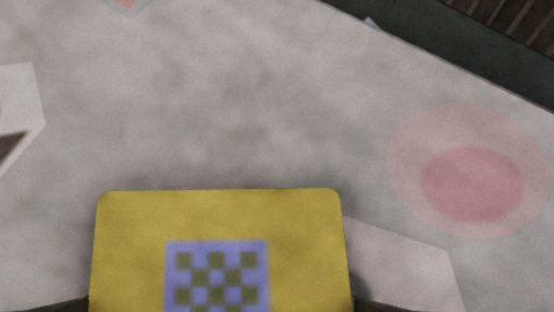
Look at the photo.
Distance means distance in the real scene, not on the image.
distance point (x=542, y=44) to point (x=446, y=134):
33.1 centimeters
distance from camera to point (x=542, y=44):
45.4 centimeters
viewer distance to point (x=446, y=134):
18.5 centimeters
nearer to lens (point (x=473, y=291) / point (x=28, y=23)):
point (x=473, y=291)
